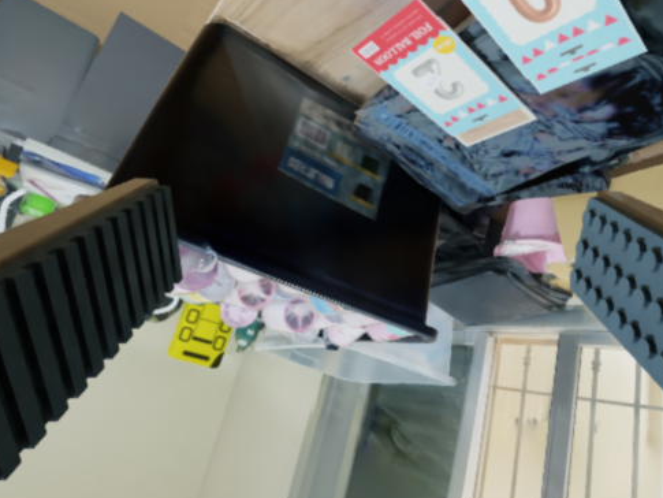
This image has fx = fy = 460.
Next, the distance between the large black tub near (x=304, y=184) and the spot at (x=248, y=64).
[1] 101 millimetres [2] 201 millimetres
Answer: 2
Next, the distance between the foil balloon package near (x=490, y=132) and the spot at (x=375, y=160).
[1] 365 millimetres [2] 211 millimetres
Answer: 2
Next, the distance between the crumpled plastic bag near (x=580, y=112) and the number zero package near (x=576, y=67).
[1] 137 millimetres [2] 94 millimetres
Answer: 2
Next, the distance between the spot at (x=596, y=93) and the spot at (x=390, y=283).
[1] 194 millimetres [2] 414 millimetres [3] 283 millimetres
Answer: 2
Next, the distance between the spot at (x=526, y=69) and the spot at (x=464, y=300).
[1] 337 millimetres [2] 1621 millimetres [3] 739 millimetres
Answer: 3
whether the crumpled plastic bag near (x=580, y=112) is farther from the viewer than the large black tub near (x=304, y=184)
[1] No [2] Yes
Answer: 1
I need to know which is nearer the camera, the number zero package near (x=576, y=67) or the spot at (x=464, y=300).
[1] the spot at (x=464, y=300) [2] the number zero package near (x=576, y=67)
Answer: 2
